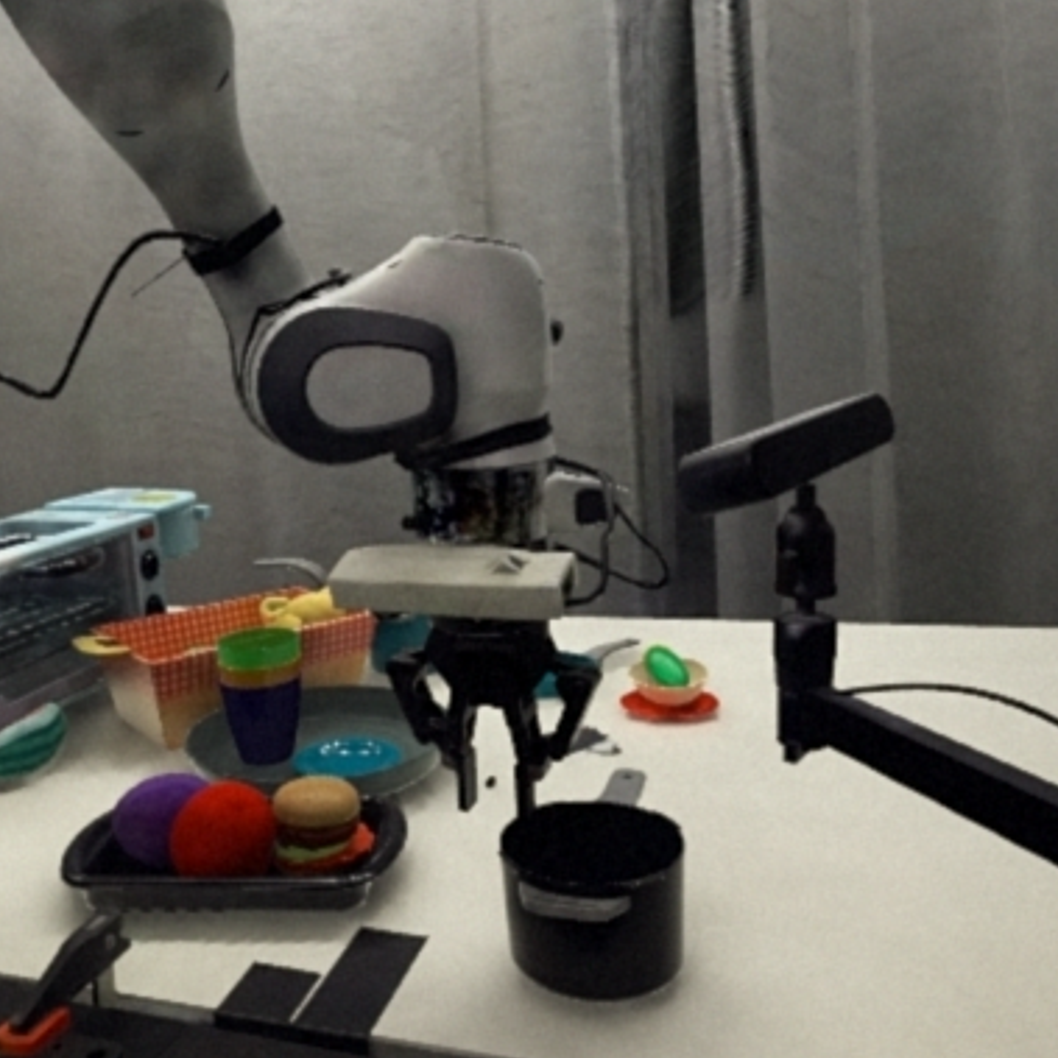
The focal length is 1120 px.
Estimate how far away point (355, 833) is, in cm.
83.8
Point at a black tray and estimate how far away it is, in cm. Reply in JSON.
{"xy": [322, 894], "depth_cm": 77.6}
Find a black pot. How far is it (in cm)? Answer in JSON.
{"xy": [618, 936], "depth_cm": 64.2}
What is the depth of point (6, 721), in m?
1.102
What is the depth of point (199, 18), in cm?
57.1
